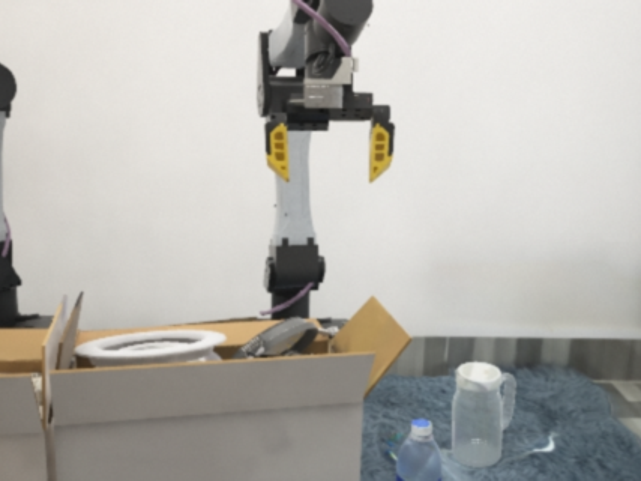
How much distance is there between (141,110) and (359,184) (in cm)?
46.7

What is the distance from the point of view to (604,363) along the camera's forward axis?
1715 millimetres

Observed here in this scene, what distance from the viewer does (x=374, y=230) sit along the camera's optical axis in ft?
5.38

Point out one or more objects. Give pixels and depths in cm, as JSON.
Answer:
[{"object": "clear jug", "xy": [484, 417], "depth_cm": 130.7}]

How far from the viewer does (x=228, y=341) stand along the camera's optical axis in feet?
2.85

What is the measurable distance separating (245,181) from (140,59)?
1.040ft

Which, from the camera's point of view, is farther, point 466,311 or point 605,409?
point 466,311

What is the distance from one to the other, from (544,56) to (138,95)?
0.82m

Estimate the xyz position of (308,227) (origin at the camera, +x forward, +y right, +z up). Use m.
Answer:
(1.179, -0.018, 0.019)

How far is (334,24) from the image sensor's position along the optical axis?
85.8 centimetres

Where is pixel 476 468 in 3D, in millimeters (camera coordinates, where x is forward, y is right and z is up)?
(1343, 273, -398)

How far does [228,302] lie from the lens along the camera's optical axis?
5.477ft

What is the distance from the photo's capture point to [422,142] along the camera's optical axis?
62.85 inches

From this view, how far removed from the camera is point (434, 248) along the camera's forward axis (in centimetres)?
165.1

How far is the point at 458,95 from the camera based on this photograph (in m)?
1.57

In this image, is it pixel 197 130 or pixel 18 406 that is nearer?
pixel 18 406

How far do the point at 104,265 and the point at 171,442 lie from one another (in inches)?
39.40

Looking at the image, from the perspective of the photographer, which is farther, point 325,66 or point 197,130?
point 197,130
